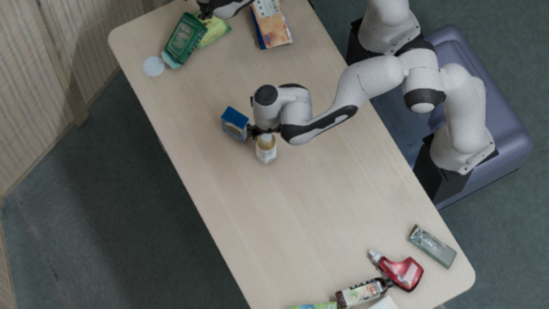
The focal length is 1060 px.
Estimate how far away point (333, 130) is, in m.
3.658
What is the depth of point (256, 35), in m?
3.783
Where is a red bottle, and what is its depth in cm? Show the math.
Position in the image: (407, 268)
Edge pixels: (392, 279), (413, 258)
Apparent span = √((413 − 392)² + (279 − 258)²) = 30 px
True span ≈ 9.9 cm
Depth = focal length × true span ÷ apparent span = 1060 × 9.9 ÷ 30 = 349.8 cm
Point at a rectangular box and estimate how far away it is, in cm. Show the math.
Position in the image: (437, 253)
Edge pixels: (411, 231), (452, 261)
Apparent span = √((452 − 411)² + (261 − 231)²) = 51 px
True span ≈ 16.5 cm
Depth = focal length × true span ÷ apparent span = 1060 × 16.5 ÷ 51 = 342.9 cm
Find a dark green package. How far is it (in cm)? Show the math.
Position in the image: (184, 30)
Edge pixels: (166, 62), (197, 19)
Apparent span = √((197 − 166)² + (62 − 19)²) = 53 px
True span ≈ 18.7 cm
Depth = focal length × true span ÷ apparent span = 1060 × 18.7 ÷ 53 = 374.0 cm
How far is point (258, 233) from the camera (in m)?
3.529
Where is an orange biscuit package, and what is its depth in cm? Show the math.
Position in the image: (269, 19)
Edge pixels: (259, 26), (285, 17)
Apparent span = √((285 − 259)² + (26 − 17)²) = 28 px
True span ≈ 10.0 cm
Depth = focal length × true span ÷ apparent span = 1060 × 10.0 ÷ 28 = 378.6 cm
